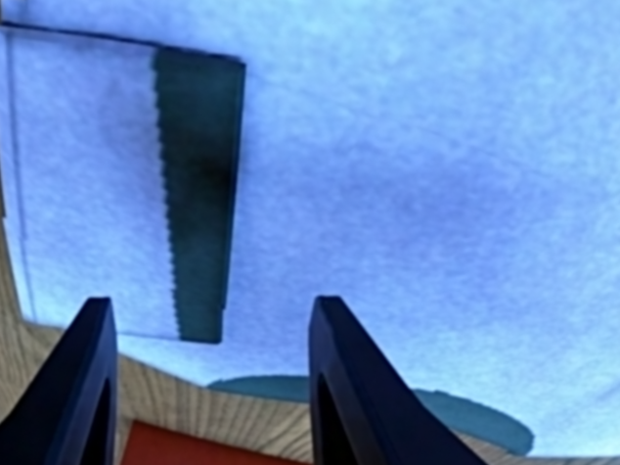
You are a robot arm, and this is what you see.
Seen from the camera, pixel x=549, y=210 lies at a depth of 0.122 metres.
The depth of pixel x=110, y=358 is 0.090 metres.
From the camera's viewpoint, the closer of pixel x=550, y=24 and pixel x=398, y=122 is pixel x=550, y=24.
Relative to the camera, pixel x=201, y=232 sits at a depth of 0.131 metres.
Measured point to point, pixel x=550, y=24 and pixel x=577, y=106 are 0.020 metres apart.
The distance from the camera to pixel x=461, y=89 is 0.100 metres.
